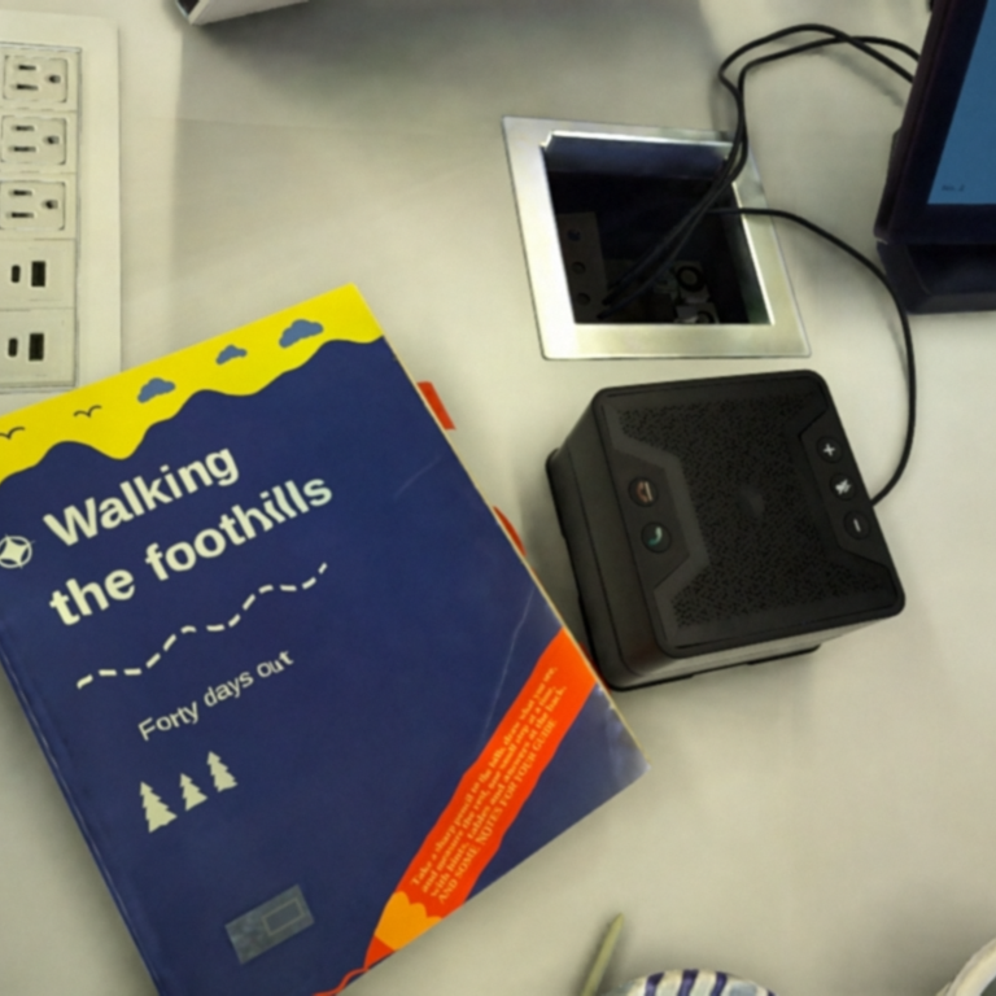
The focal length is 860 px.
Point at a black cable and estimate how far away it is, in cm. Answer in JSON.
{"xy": [878, 274], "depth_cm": 51.0}
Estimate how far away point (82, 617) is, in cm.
30.6
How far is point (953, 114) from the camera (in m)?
0.43
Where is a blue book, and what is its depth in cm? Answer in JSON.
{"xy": [208, 515], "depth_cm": 32.9}
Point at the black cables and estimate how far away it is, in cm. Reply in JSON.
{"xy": [713, 199], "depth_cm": 50.1}
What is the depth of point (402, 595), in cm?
33.5
